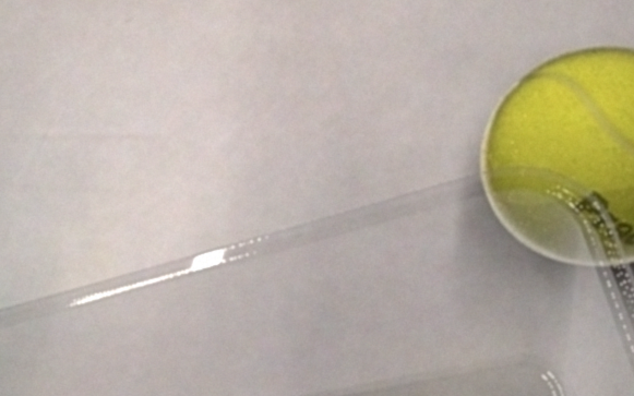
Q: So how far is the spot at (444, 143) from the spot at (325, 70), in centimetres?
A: 7.1 cm
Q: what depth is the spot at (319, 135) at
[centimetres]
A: 29.6 cm
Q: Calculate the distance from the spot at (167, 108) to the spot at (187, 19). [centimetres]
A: 5.7 cm
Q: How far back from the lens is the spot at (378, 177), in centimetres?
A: 27.7 cm
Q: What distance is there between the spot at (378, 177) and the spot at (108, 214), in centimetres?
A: 13.1 cm
